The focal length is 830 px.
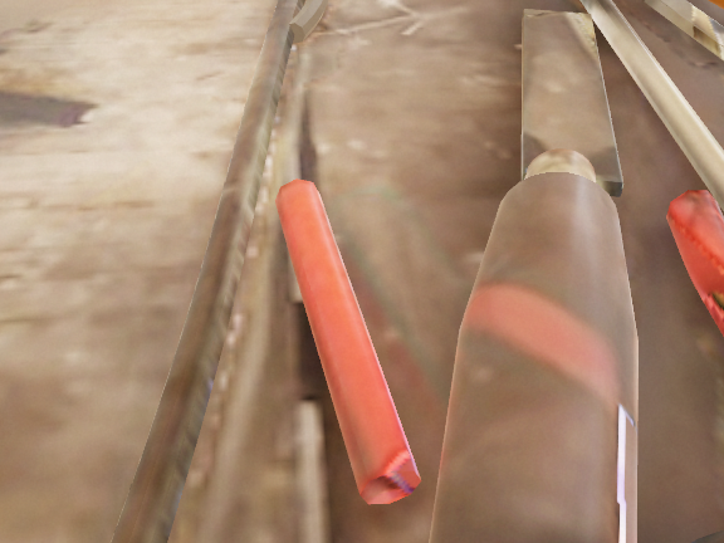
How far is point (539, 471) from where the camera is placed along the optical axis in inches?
4.36

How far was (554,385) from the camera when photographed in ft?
0.400

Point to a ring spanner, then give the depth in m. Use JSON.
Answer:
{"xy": [679, 11], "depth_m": 0.273}

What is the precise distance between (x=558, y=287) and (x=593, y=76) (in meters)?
0.116

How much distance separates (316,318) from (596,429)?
6.4 cm

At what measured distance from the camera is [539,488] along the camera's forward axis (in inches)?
4.28

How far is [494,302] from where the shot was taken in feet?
0.463

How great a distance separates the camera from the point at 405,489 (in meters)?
0.142

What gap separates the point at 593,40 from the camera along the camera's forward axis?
0.254 meters

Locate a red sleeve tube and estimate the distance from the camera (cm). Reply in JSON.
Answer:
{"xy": [357, 387], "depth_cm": 14.9}

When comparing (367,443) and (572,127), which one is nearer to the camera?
(367,443)

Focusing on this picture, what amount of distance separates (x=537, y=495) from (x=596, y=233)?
0.207ft

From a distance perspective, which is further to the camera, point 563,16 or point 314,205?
point 563,16

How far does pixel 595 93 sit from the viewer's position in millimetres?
224

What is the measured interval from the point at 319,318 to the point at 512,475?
0.061 m

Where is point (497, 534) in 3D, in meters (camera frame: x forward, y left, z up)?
(0.105, -0.017, -0.034)

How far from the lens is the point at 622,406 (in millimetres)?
125

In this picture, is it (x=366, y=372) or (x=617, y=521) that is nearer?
(x=617, y=521)

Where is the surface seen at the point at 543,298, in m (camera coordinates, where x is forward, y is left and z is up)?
(0.137, -0.030, -0.004)
